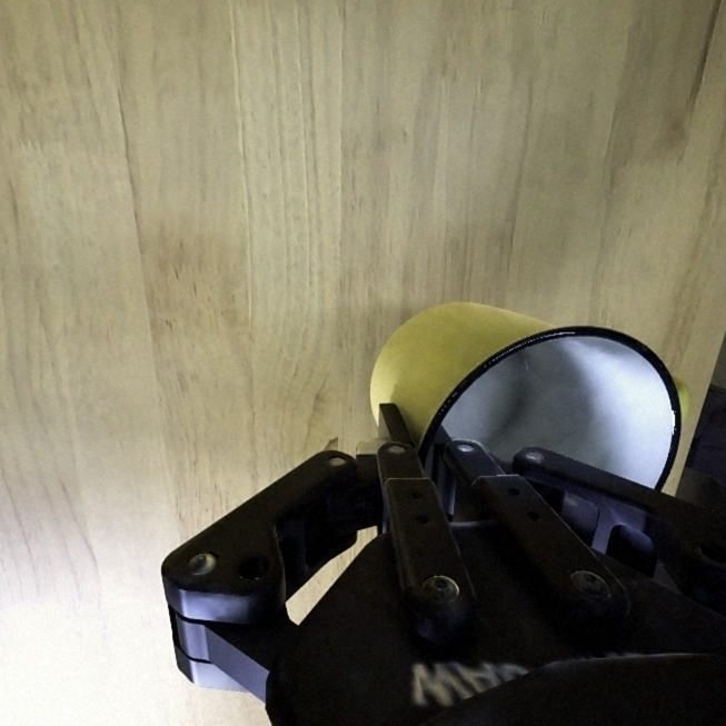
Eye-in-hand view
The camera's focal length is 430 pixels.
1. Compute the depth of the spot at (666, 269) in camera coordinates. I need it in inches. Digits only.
11.3
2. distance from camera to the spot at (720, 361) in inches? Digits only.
49.2
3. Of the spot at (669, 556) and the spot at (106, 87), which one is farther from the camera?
spot at (106, 87)
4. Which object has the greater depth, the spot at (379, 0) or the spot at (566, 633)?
spot at (379, 0)
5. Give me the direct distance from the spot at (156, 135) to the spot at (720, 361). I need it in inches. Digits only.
59.4
